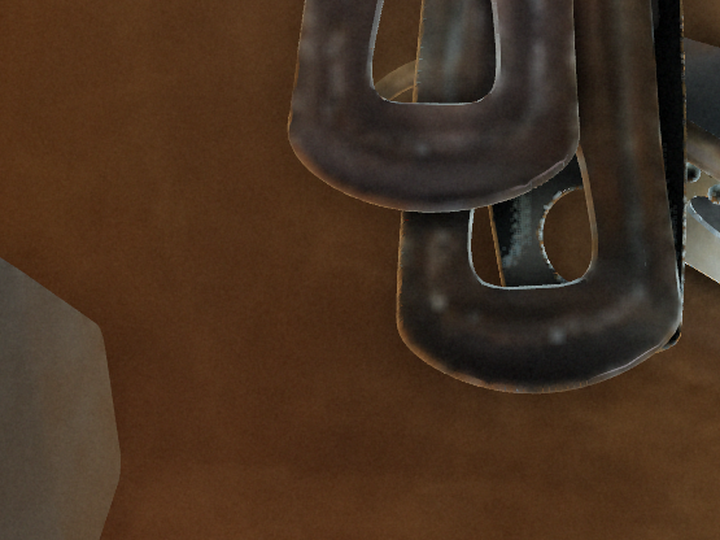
What's the z-distance of point column 222, row 399 from the camera?
0.162 metres

What's the z-distance of point column 39, row 252 from the camera?
0.166 metres

What's the z-distance of point column 642, row 508 from the camera?
0.157 metres

What's the z-distance of point column 162, row 239 from the camera?
0.165 metres

What's the z-distance of point column 387, row 449 from the camera?
0.160 metres

What's the z-distance of point column 461, row 281 from the camera?
0.109 metres

